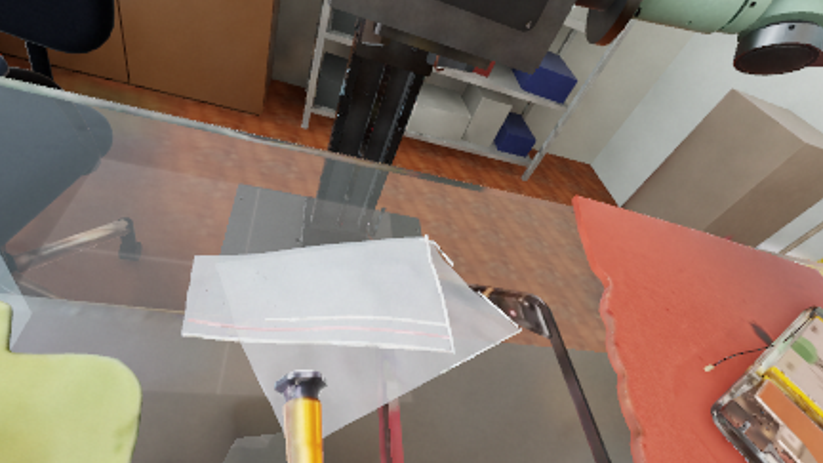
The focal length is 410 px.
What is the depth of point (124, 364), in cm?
10.5
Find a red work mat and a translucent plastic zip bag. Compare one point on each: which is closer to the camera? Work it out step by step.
Red work mat: at (738, 305), depth ≈ 22.0 cm
Translucent plastic zip bag: at (349, 330), depth ≈ 12.1 cm
Depths: 12.1 < 22.0
Closer: translucent plastic zip bag
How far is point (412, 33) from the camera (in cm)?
48.4
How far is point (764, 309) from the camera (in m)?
0.23
